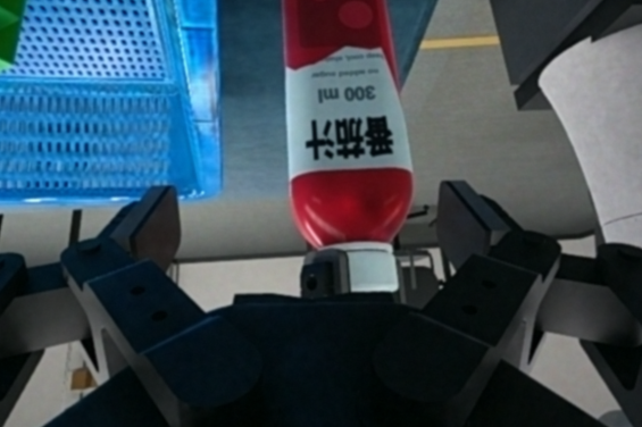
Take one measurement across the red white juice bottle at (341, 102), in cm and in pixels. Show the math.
Real size: about 5.9 cm
Edge pixels: (286, 105), (400, 99)
Apparent size = sqrt((400 - 286)^2 + (105 - 99)^2) = 114 px
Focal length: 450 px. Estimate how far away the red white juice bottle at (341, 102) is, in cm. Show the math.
Distance from the camera = focal length * real size / apparent size = 450 * 5.9 / 114 = 23.3 cm
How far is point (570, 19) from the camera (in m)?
0.366
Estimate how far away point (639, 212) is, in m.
0.327
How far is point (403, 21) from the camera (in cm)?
35.0
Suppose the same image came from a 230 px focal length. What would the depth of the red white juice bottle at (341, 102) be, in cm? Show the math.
Distance from the camera = focal length * real size / apparent size = 230 * 5.9 / 114 = 11.9 cm
